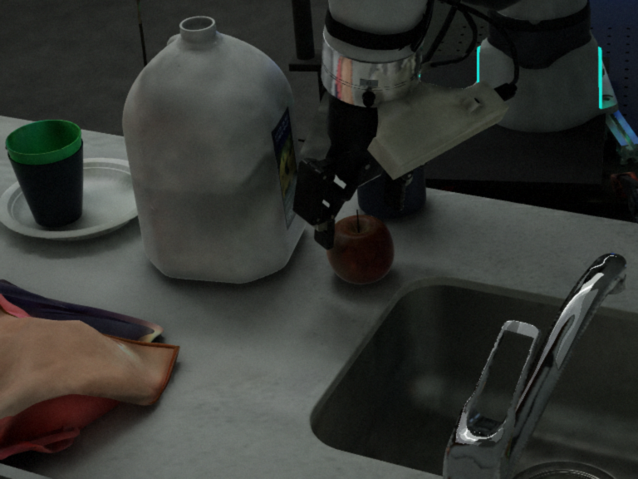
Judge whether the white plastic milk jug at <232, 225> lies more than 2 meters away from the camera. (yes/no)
no
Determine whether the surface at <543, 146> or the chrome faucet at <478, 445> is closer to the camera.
The chrome faucet at <478, 445>.
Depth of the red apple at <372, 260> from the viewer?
Looks like 1.36 meters.
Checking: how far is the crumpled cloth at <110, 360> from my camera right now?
About 1.25 meters from the camera.
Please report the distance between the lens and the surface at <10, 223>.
Roughly 1.51 meters.
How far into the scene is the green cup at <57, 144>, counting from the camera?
I'd estimate 1.54 meters.
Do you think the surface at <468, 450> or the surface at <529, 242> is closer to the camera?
The surface at <468, 450> is closer to the camera.
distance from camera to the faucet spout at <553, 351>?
1.09 meters or so.
